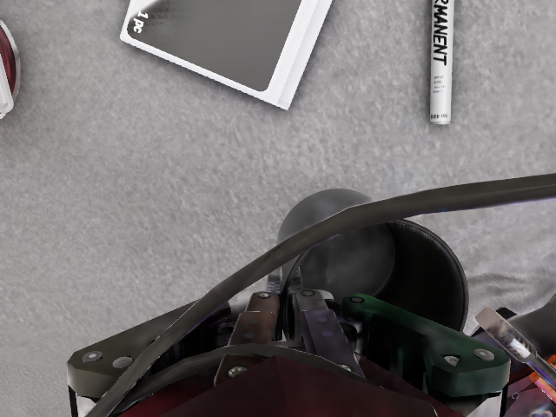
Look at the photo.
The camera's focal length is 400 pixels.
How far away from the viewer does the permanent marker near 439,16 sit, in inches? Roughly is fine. 11 inches
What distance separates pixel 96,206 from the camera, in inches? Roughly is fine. 12 inches
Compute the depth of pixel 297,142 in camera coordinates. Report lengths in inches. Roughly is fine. 12 inches
